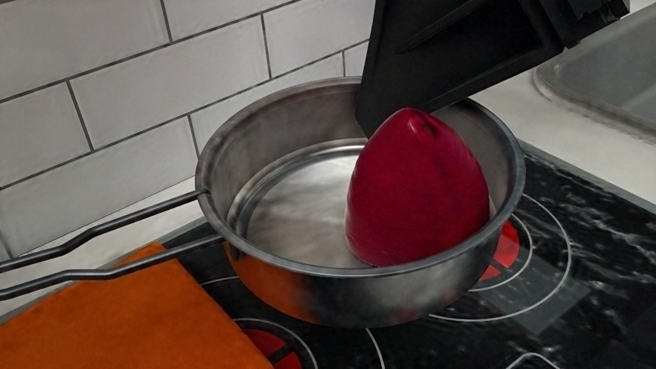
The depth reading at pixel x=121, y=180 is 0.299m.
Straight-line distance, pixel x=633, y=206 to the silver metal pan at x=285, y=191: 0.161m.
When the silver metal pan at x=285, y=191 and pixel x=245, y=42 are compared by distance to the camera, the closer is the silver metal pan at x=285, y=191.
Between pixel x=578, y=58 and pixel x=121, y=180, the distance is 0.292m.
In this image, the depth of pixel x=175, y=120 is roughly 0.303m.
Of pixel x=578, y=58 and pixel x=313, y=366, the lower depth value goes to pixel x=313, y=366.
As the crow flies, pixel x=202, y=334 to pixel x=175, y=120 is 0.121m.
